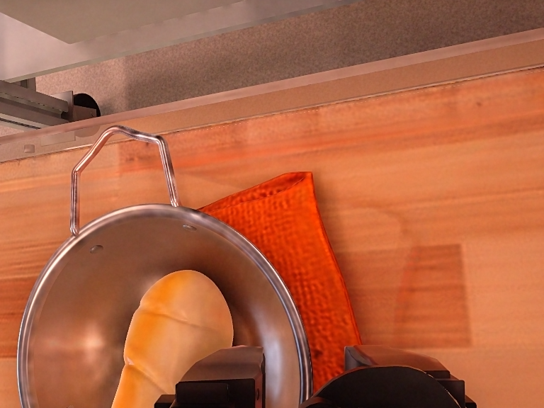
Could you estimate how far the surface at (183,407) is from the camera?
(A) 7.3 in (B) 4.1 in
(B) 4.1 in

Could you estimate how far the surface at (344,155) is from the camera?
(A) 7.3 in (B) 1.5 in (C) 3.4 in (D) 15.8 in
(A) 7.3 in

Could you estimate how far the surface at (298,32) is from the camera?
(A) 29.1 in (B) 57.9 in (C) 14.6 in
(A) 29.1 in

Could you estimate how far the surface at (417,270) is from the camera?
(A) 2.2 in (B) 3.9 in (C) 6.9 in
(C) 6.9 in

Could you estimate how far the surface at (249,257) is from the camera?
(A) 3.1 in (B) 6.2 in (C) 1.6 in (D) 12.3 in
(B) 6.2 in

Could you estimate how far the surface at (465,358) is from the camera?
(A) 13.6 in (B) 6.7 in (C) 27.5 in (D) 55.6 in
(B) 6.7 in

